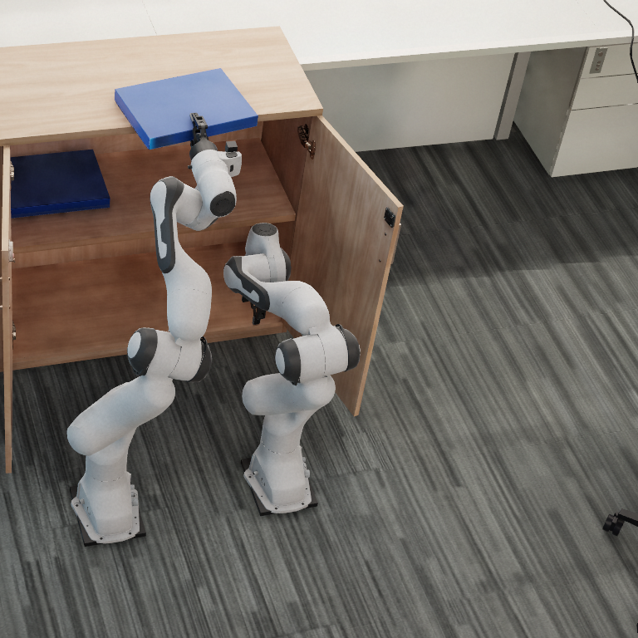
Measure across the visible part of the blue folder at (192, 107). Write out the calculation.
Physical size ≈ 32.7 cm
Edges: (128, 120), (243, 97)
Size in pixels = √((243 − 128)² + (120 − 97)²) = 117 px
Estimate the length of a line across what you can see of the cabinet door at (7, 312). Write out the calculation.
Physical size ≈ 91.0 cm
Edges: (6, 145), (9, 472)
Size in pixels = √((9 − 6)² + (472 − 145)²) = 327 px
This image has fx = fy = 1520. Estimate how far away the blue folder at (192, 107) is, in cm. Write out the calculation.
Distance from the camera = focal length × physical size / size in pixels = 1520 × 32.7 / 117 = 424.8 cm
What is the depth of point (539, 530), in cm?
436.9
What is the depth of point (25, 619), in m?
3.93
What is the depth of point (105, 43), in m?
4.30
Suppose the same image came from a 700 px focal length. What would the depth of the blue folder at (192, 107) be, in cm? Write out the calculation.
Distance from the camera = focal length × physical size / size in pixels = 700 × 32.7 / 117 = 195.6 cm
